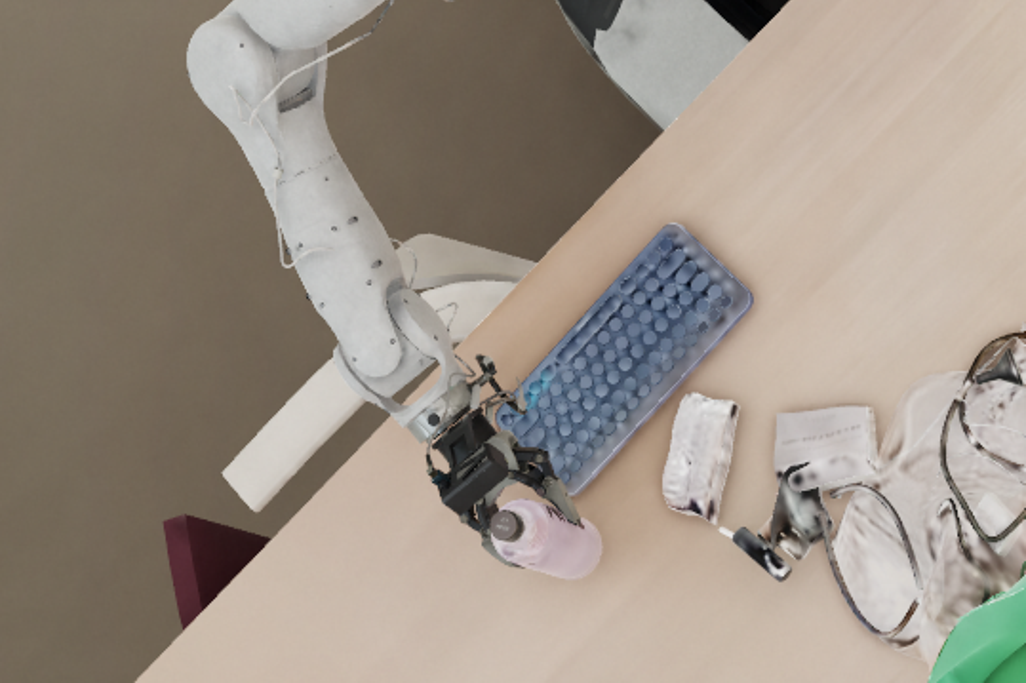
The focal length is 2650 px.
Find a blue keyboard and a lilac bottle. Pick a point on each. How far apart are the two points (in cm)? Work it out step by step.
Blue keyboard: at (636, 314), depth ≈ 271.6 cm
Lilac bottle: at (547, 554), depth ≈ 255.0 cm
Offset in the image plane ≈ 25.3 cm
Depth offset = 271.6 − 255.0 = 16.6 cm
Total distance = √(offset in the image plane² + depth offset²) = √(25.3² + 16.6²) = 30.3 cm
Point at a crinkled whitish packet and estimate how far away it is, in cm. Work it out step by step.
Pixel: (695, 463)
Edge pixels: (687, 513), (711, 399)
Size in the image = √((711 − 687)² + (513 − 399)²) = 116 px
True size ≈ 11.6 cm
Depth = focal length × true size / size in the image = 2650 × 11.6 / 116 = 265.0 cm
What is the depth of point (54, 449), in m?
3.958
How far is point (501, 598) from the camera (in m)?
2.736
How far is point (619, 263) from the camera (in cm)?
275.4
